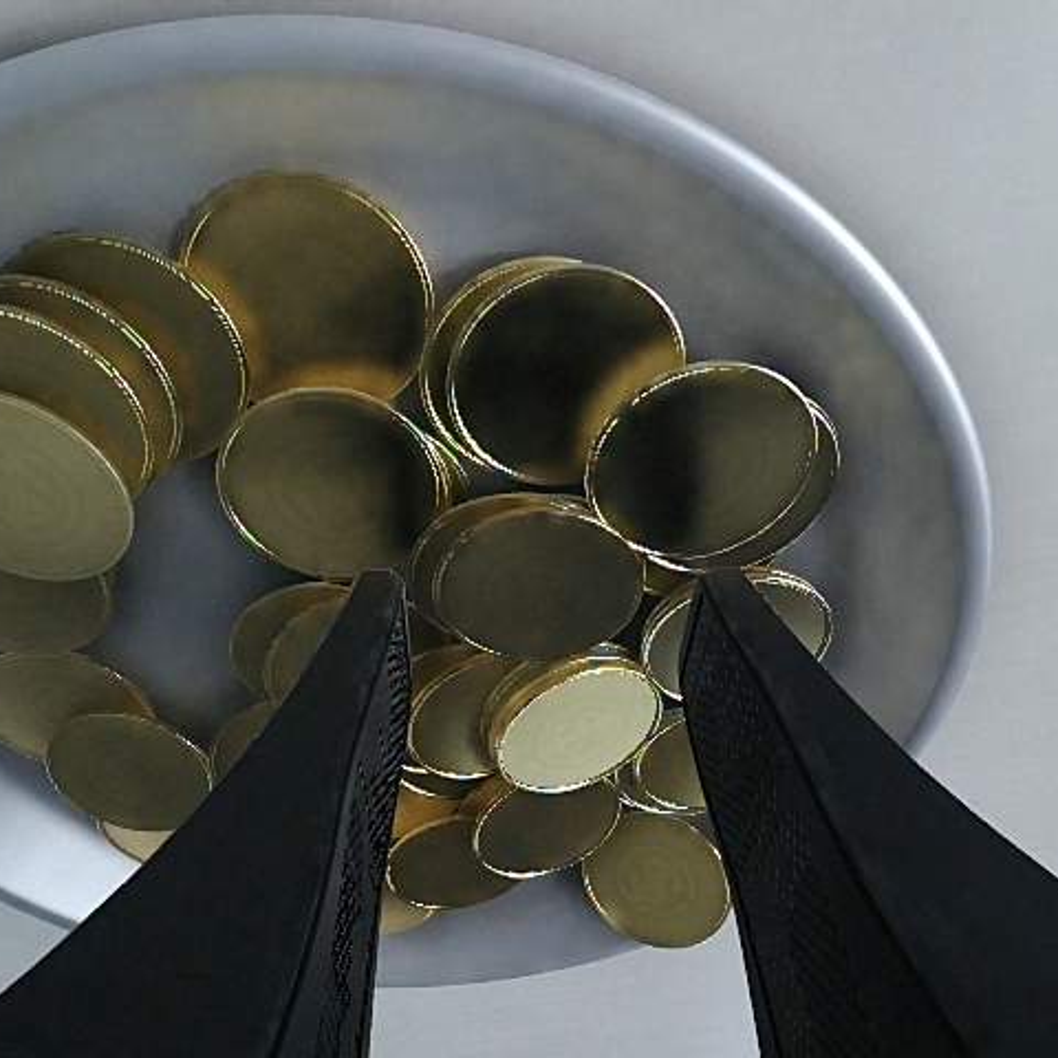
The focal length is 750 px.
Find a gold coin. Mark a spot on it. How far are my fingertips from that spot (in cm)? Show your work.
Where the fingertips would meet: at (548, 611), depth ≈ 11.0 cm
Gold coin: at (554, 556), depth ≈ 11.6 cm
Forward = object depth − fingertip depth = 11.6 − 11.0 = 0.6 cm
Right of the fingertips ≈ 0.1 cm
Down from the fingertips ≈ -0.8 cm
Distance = √(forward² + right² + down²) = √(0.6² + 0.1² + (-0.8)²) = 1.0 cm
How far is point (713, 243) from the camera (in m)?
0.092
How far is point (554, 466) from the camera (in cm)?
11.4
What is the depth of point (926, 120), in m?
0.094
